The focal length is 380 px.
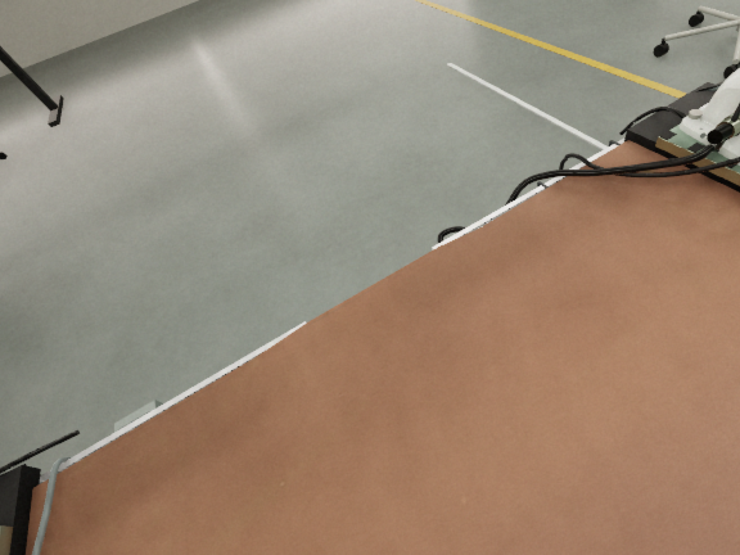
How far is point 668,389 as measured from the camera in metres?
0.32

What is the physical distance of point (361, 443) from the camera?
37.5cm

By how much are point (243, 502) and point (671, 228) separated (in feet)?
1.81

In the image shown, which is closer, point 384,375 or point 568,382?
point 568,382

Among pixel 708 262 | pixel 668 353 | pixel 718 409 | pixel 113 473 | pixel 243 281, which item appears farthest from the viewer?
pixel 243 281

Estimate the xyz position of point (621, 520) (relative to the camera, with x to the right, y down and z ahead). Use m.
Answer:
(0.197, 0.191, 0.274)

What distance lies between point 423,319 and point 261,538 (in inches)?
10.15

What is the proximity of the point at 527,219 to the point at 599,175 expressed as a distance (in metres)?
0.11

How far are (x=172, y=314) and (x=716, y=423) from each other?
1.78 metres

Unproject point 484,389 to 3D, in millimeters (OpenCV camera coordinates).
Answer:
(117, 113, 368)

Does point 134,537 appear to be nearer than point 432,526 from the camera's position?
No

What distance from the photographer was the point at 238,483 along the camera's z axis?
1.279 ft

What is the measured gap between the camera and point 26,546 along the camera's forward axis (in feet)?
1.37

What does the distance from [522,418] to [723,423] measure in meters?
0.17

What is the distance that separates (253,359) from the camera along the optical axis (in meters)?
0.48

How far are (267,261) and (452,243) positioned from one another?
52.97 inches

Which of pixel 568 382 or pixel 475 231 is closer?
pixel 568 382

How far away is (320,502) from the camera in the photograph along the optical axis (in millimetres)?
354

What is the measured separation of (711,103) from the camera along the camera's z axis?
43.1 cm

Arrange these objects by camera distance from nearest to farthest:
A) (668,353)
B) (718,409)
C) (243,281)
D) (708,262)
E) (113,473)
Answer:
(718,409) < (668,353) < (708,262) < (113,473) < (243,281)

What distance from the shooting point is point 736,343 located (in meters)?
0.32

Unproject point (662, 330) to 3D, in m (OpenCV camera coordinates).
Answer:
(0.295, 0.054, 0.347)

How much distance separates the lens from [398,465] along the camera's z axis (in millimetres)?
352
